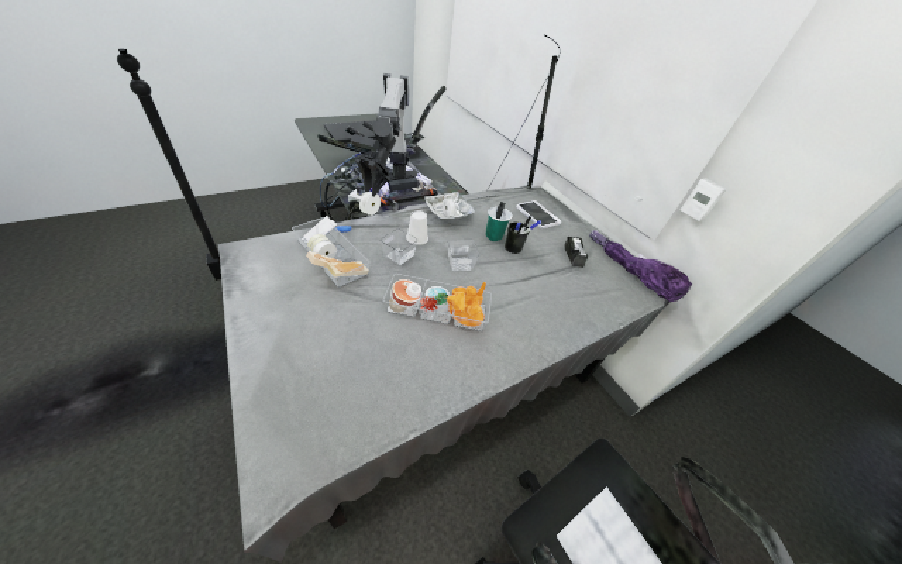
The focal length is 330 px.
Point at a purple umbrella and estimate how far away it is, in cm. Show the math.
Location: (675, 289)
Endpoints: (592, 231), (686, 294)
Apparent size = sqrt((686 - 592)**2 + (294 - 231)**2) = 113 px
True size ~ 44.1 cm
Depth = focal length * true size / apparent size = 330 * 44.1 / 113 = 128.8 cm
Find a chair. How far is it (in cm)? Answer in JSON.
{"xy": [634, 494], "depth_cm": 101.2}
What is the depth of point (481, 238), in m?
1.41
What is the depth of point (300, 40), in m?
2.31
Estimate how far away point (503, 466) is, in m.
1.46
